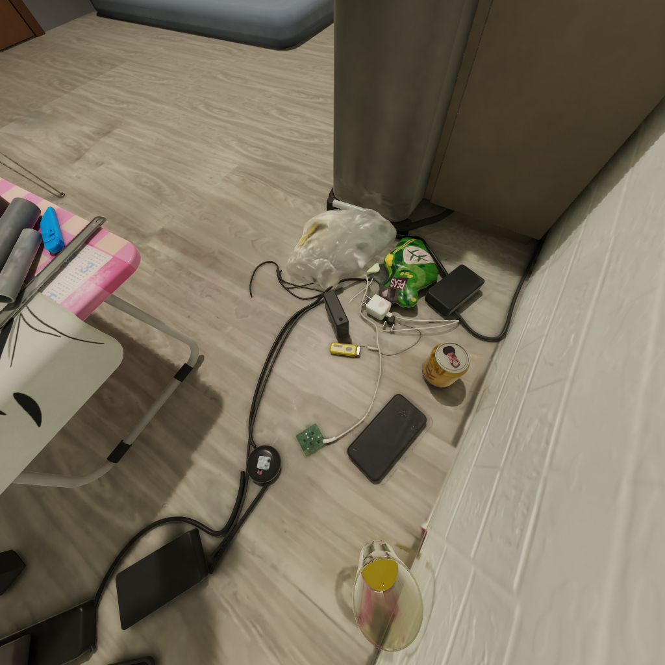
Need depth of the green snack bag seen at column 404, row 263 from the camera. [inches] Round it.
Approximately 24 inches.
Could you figure out which of the surface at column 601, row 544 and the glass mug seen at column 387, row 628 is farther away?
The glass mug seen at column 387, row 628.
Checking: how far is the plastic bag seen at column 332, row 257 from my camera right now? [inches] Round it.
Approximately 24 inches.
Determine whether the gold drink can seen at column 450, row 363 is positioned farther from the camera than the surface at column 622, row 621. (yes/no)
Yes.
The surface at column 310, row 79 is how far from the camera? [inches] Round it.
Approximately 44 inches.
I'd like to know how much farther the surface at column 293, row 295 is than the surface at column 566, row 308 from where the camera is. [inches] Round it.
Approximately 11 inches.
